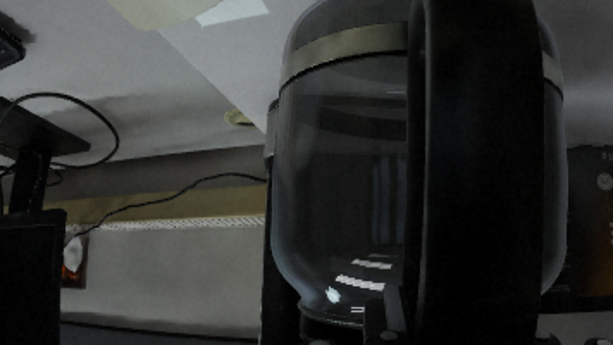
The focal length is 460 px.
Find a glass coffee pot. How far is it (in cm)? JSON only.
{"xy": [386, 140], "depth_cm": 16.3}
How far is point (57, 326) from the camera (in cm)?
51.5
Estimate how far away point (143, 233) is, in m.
0.863
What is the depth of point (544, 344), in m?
0.118
